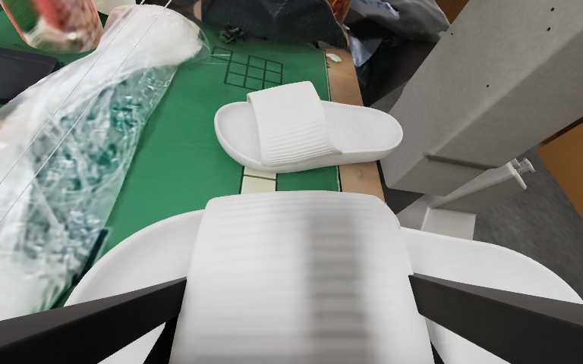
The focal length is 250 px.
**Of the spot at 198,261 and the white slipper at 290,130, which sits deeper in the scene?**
the white slipper at 290,130

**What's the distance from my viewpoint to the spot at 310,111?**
27.5 cm

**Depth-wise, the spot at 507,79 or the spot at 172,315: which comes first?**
the spot at 172,315

